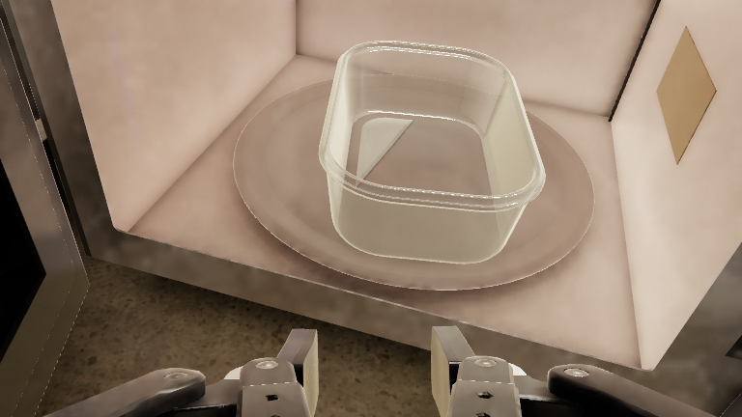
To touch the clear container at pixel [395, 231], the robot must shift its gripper 1 cm to the right, 3 cm up and 15 cm forward.
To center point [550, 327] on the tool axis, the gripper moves 10 cm to the right and 3 cm down.
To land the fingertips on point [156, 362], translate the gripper 13 cm to the left, 5 cm down and 16 cm forward.
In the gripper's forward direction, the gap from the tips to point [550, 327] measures 15 cm.
